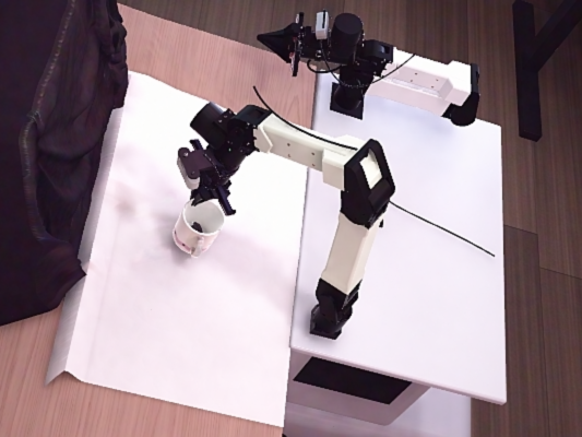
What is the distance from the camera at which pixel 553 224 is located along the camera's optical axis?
3.54 m

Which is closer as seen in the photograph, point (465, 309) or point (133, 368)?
point (133, 368)

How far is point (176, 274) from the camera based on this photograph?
6.804 ft

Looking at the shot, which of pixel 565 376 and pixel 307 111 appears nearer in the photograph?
pixel 307 111

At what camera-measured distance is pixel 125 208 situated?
83.11 inches

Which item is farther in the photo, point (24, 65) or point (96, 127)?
point (96, 127)

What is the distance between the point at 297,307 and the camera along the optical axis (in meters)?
2.12

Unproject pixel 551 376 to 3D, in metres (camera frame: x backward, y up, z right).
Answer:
(-3.207, -0.468, 0.774)

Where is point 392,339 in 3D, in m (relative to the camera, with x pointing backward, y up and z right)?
(-2.157, -0.241, 0.203)

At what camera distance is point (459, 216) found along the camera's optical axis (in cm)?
239.0

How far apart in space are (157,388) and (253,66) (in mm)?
835

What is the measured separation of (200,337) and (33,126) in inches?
22.23

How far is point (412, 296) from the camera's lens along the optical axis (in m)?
2.23

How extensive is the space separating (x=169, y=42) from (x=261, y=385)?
2.706 ft

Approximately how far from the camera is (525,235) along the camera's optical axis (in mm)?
3474

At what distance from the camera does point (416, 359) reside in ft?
7.05

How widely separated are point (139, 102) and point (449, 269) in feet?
2.44
